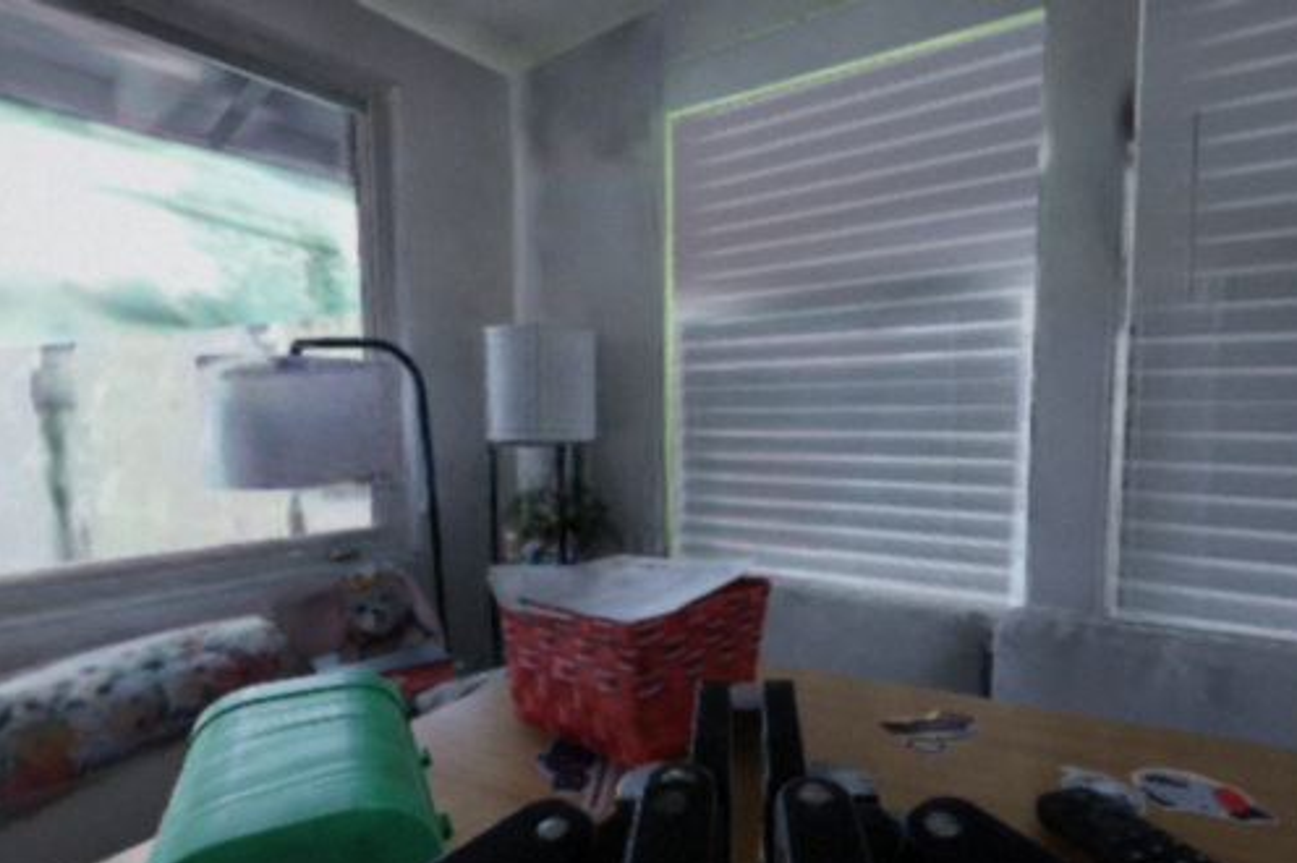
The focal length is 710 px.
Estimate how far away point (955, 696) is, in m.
0.498
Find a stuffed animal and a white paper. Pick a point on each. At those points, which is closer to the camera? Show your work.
Stuffed animal: at (372, 610), depth ≈ 157.2 cm
White paper: at (641, 592), depth ≈ 45.4 cm
Depths: 45.4 < 157.2
Answer: white paper
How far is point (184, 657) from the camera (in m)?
1.150
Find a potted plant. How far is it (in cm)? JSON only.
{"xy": [545, 545], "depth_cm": 198.5}
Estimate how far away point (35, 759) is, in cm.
97.6
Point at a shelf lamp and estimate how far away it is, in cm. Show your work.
Location: (542, 380)
Edge pixels: (537, 322), (537, 447)
Size in pixels = 447 - 322 = 125 px
Real size ≈ 32.5 cm
Depth = focal length * real size / size in pixels = 710 * 32.5 / 125 = 184.6 cm
